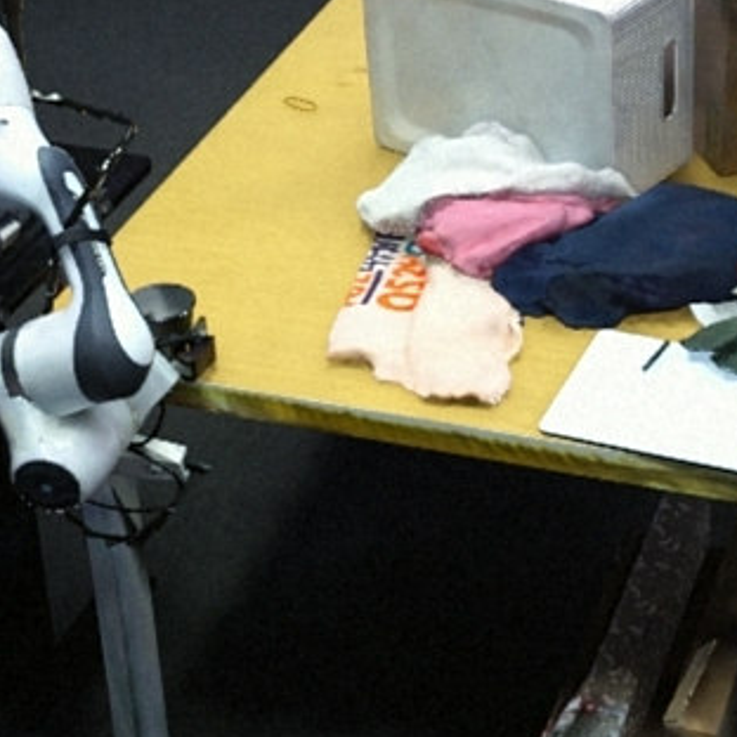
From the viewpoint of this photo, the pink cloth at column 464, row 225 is 7.9 ft away.
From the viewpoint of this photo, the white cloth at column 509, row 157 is 8.2 ft away.
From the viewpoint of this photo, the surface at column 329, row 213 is 8.5 ft away.
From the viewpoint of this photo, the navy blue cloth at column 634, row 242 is 7.8 ft away.
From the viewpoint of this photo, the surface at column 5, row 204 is 6.8 ft away.
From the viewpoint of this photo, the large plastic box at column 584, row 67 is 8.0 ft away.
